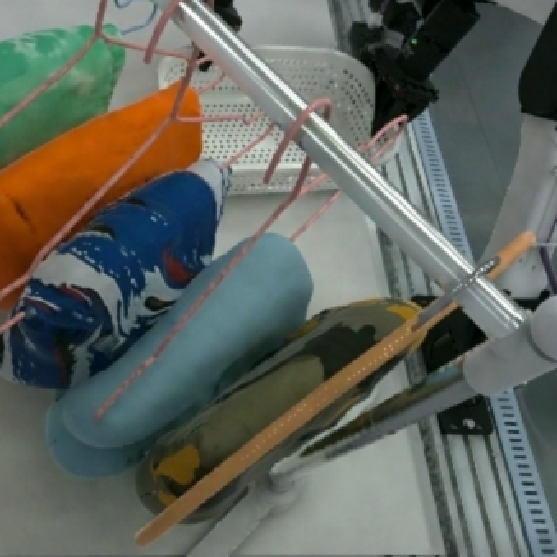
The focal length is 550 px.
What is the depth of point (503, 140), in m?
1.005
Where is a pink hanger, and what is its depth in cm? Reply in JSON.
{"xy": [115, 178], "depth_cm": 38.1}
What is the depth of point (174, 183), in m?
0.496
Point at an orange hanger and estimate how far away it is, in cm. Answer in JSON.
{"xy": [268, 436], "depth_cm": 32.6}
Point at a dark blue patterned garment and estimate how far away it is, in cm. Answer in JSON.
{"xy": [143, 273], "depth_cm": 46.5}
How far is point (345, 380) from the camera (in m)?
0.323
